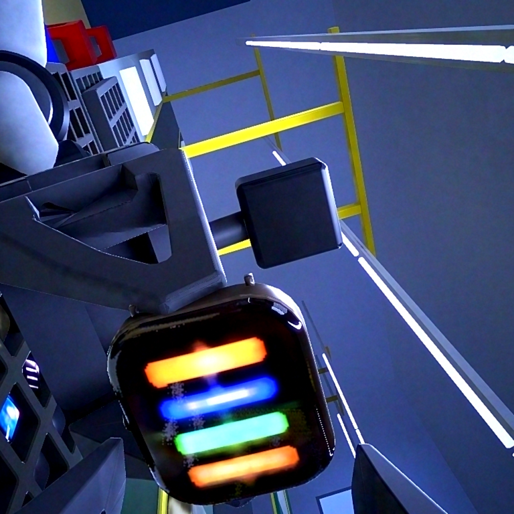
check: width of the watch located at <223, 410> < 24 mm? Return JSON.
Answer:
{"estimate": false}
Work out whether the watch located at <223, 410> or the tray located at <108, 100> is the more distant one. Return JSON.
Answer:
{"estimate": "tray"}
